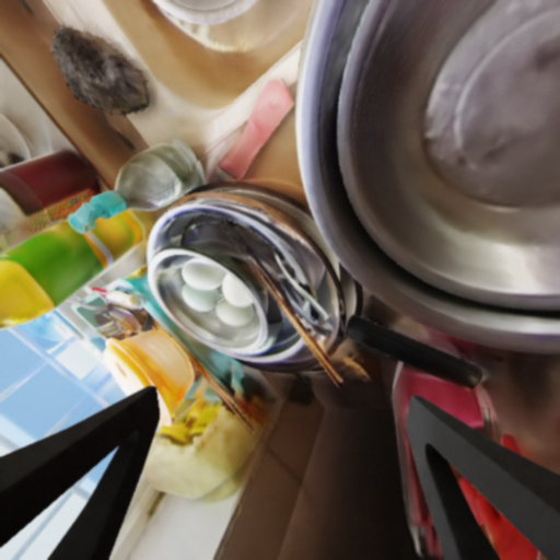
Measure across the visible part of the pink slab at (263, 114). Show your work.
Physical size ~ 13.0 cm
Endpoints: (223, 171), (285, 84)
Apparent size = sqrt((285 - 223)**2 + (171 - 84)**2) = 107 px
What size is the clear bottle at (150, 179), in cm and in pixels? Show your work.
Physical size ~ 10.3 cm
Endpoints: (120, 195), (189, 161)
Apparent size = sqrt((189 - 120)**2 + (195 - 161)**2) = 77 px
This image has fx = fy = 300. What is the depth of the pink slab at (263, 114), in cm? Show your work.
Distance from the camera = focal length * physical size / apparent size = 300 * 13.0 / 107 = 36.4 cm
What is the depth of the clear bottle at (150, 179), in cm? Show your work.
Distance from the camera = focal length * physical size / apparent size = 300 * 10.3 / 77 = 40.1 cm
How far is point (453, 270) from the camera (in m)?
0.29
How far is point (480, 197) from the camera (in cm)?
30.2
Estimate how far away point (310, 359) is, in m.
0.41
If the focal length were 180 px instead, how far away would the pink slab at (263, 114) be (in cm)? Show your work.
Distance from the camera = focal length * physical size / apparent size = 180 * 13.0 / 107 = 21.9 cm
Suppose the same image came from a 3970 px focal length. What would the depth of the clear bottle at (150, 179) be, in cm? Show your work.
Distance from the camera = focal length * physical size / apparent size = 3970 * 10.3 / 77 = 531.1 cm
